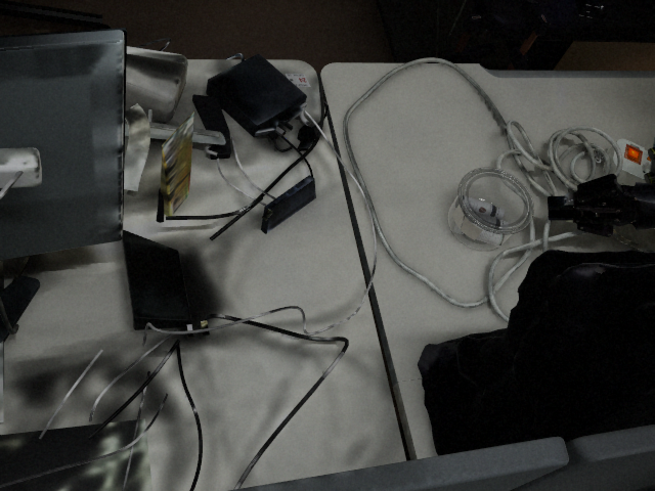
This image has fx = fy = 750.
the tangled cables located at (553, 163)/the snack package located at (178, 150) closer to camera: The snack package
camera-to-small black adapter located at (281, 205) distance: 1115 millimetres
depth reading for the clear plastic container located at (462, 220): 1174 millimetres
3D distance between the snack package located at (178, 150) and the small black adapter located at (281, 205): 182 millimetres
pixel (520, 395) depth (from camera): 840 millimetres
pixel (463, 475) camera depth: 599 millimetres
